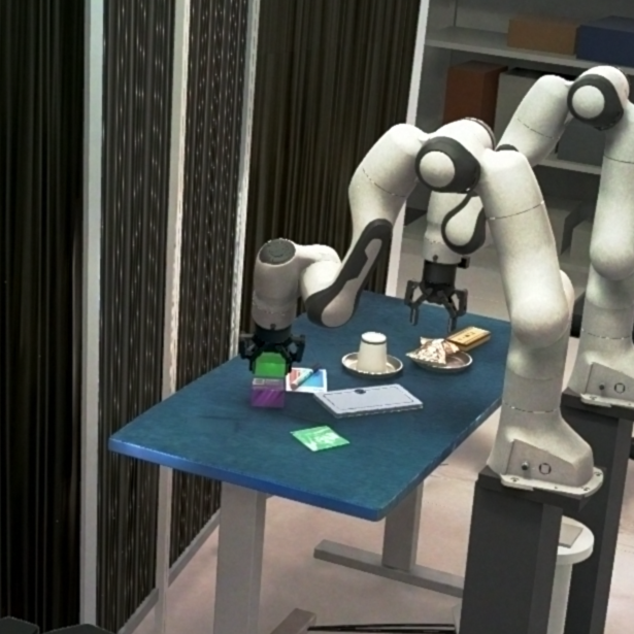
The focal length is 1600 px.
Question: For this image, is the camera closer to the purple box at (262, 388) or not, when compared with pixel (295, 629)? Format: JSON
Answer: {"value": true}

Question: Estimate, in the real 3D scene, the distance from the clear plastic lid at (345, 404) to the purple box at (262, 388). I need it in metres. Format: JSON
Answer: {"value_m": 0.18}

Question: What distance separates the white cup at (368, 359) from the snack bag at (438, 355) in metres? Format: JSON
Answer: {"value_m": 0.17}

